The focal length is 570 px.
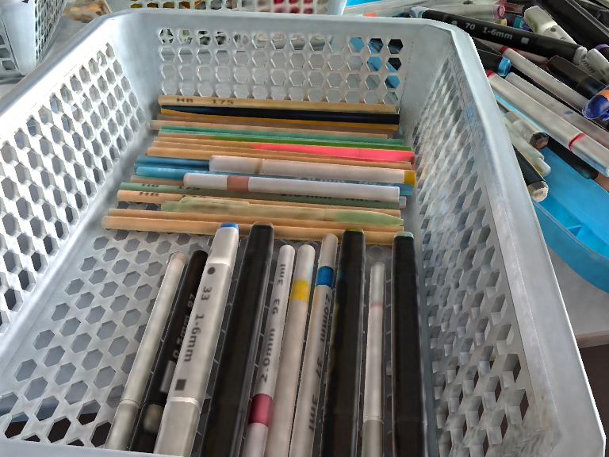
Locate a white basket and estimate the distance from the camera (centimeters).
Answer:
(541, 338), 17.4 centimeters

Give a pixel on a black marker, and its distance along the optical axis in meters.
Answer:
(345, 303), 0.269 meters

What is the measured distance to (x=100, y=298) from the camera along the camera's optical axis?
292 mm

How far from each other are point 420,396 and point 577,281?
130mm

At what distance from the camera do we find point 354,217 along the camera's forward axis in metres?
0.330

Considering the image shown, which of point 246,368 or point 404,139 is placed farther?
point 404,139

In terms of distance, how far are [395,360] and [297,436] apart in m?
0.054

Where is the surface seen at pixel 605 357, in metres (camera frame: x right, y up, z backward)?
(0.167, -0.071, -0.314)

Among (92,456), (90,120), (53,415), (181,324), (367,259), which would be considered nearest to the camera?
(92,456)

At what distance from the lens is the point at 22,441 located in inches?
5.83

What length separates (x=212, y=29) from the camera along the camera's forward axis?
0.404 m

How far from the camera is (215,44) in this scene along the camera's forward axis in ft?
1.338

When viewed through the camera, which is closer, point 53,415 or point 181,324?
point 53,415

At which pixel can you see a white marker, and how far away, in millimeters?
(216, 283), 280 millimeters

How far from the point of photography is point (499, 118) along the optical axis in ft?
0.930

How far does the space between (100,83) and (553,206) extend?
381 millimetres

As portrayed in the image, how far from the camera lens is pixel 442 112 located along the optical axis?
0.351 metres

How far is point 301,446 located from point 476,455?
0.066 meters

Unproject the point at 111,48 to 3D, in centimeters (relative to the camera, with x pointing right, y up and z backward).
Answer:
(-13.4, 12.5, -39.3)

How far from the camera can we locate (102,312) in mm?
288

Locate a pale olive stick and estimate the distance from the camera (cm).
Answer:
(282, 212), 33.4 cm
